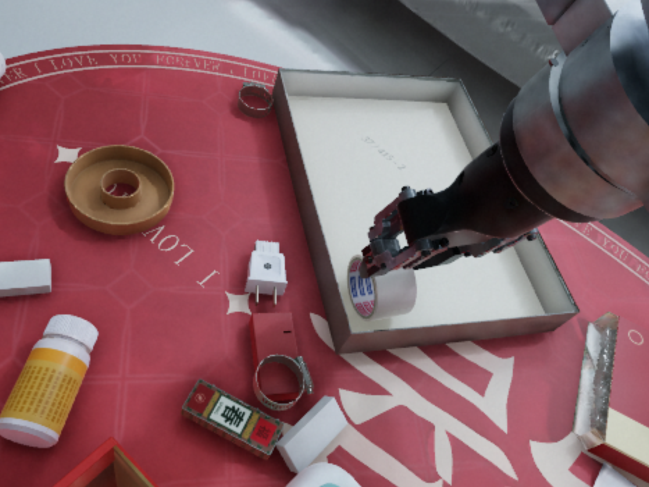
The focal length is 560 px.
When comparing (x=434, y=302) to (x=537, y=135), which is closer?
(x=537, y=135)

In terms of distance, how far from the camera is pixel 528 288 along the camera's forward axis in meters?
0.522

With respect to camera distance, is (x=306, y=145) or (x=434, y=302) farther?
(x=306, y=145)

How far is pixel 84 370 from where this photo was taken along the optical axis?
14.01 inches

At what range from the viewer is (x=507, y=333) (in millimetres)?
479

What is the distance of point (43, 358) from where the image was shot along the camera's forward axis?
1.116 ft

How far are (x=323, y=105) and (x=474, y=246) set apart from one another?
28.3 centimetres

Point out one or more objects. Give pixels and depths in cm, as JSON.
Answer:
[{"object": "hose clamp", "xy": [257, 89], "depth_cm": 56.7}, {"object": "white power plug", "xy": [261, 273], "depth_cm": 43.5}, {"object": "brown ring dish", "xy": [129, 160], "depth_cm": 48.4}, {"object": "yellow label pill bottle", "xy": [42, 397], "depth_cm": 32.7}, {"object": "small patterned box", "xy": [246, 427], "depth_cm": 37.2}]

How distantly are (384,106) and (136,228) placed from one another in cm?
31.0

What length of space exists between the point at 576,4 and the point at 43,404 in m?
0.342

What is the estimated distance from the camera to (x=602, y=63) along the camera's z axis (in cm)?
20.3

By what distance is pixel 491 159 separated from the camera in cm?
27.8

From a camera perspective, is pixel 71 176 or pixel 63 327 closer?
pixel 63 327

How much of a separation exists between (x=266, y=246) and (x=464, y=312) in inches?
7.14

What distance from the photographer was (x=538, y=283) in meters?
0.517

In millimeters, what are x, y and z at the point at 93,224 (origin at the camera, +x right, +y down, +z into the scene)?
(-178, -15, 430)

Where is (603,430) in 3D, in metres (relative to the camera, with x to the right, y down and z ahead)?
(0.225, 0.150, 0.453)

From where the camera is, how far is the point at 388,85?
60.6cm
